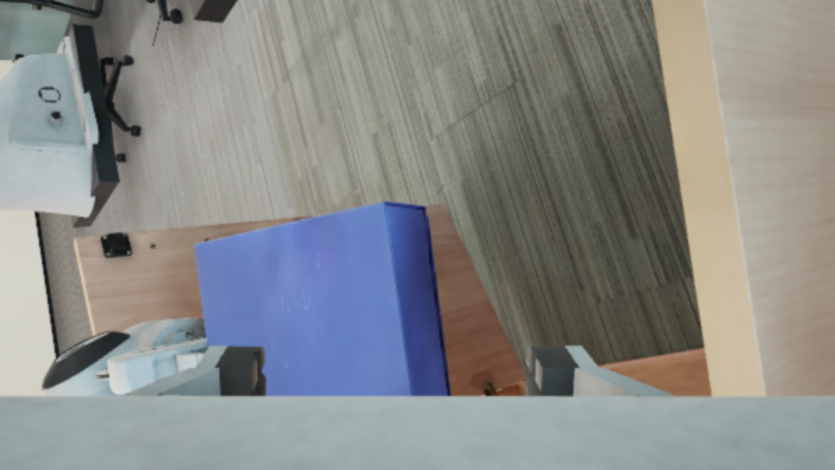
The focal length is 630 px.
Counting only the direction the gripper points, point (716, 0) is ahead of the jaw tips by 61 millimetres.
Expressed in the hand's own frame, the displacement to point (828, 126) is 187 millimetres right, 62 millimetres up and 105 millimetres forward.
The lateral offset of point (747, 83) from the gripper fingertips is 127 millimetres right.
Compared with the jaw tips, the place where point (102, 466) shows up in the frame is lower.
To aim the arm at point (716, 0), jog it 112 millimetres right and 109 millimetres up.
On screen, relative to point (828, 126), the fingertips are lower.
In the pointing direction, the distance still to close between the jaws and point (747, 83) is 63 millimetres.
